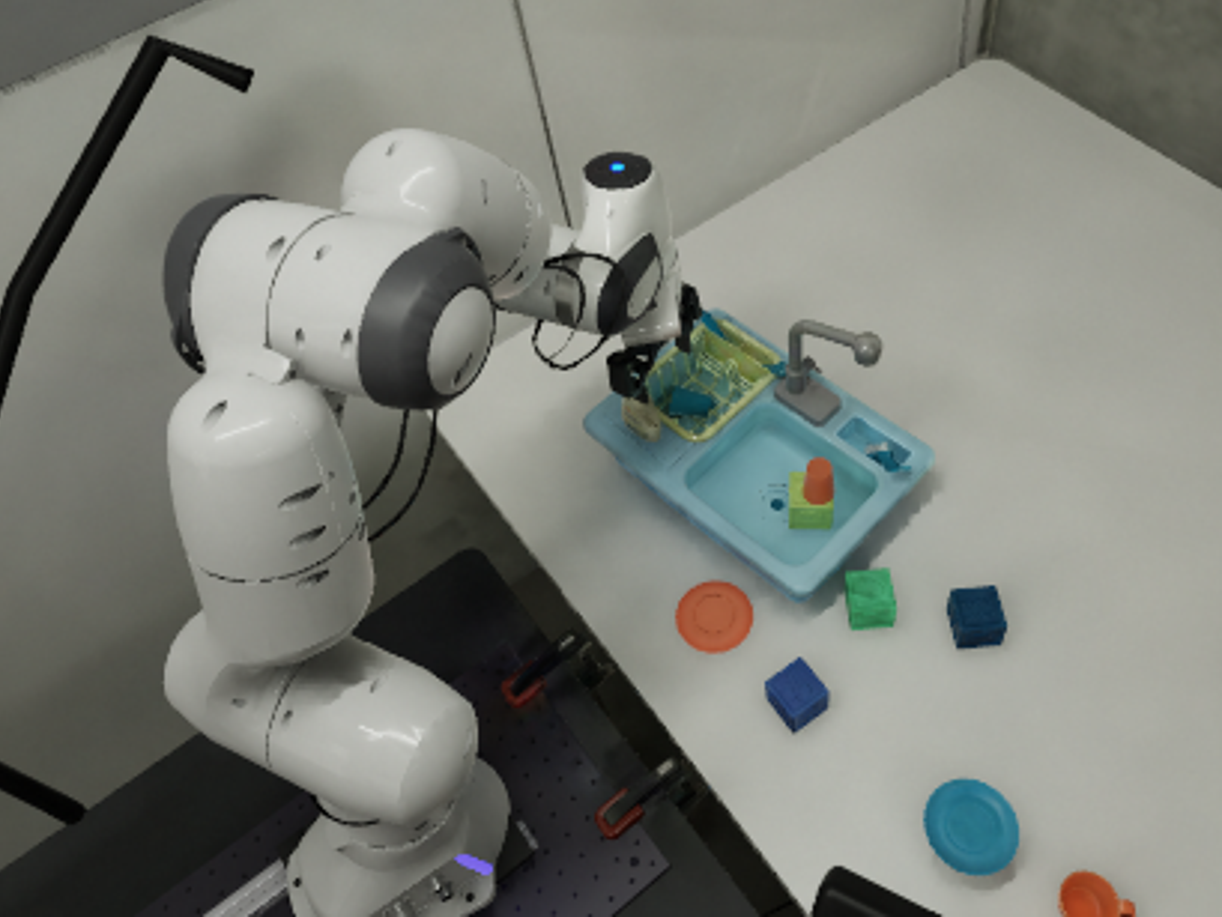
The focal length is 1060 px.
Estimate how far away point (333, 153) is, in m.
1.255
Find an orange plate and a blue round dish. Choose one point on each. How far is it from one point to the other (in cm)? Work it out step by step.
Orange plate: pixel (709, 619), depth ~ 132.3 cm
Blue round dish: pixel (978, 834), depth ~ 110.9 cm
Difference across the image ~ 32.6 cm
Depth difference = 132.3 - 110.9 = 21.4 cm
Total distance = sqrt(difference across the image**2 + depth difference**2) = sqrt(32.6**2 + 21.4**2) = 39.0 cm
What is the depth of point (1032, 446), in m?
1.442
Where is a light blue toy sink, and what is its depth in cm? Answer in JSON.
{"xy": [727, 479], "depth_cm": 140.7}
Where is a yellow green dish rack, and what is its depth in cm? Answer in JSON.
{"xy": [736, 362], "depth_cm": 147.7}
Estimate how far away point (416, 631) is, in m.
1.236
